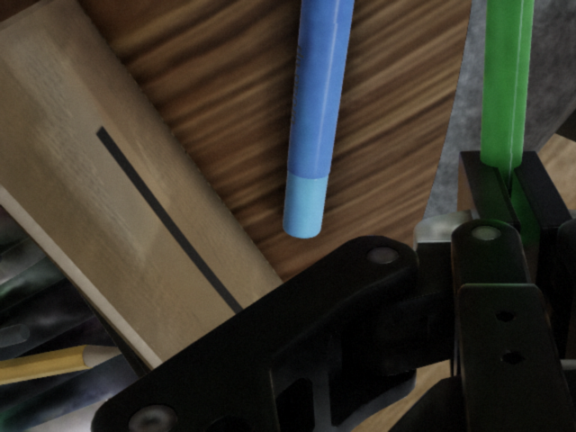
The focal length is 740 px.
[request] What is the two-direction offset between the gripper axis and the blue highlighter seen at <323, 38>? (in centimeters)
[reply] left 4.3 centimeters; up 1.4 centimeters
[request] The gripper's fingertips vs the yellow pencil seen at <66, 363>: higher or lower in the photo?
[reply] higher
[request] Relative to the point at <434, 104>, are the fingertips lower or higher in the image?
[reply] lower
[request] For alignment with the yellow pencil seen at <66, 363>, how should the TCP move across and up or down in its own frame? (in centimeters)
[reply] left 12.9 centimeters; down 8.4 centimeters
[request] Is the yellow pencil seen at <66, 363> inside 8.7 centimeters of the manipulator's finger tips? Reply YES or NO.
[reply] NO
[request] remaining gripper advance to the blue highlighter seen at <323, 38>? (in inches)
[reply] 3.4 inches
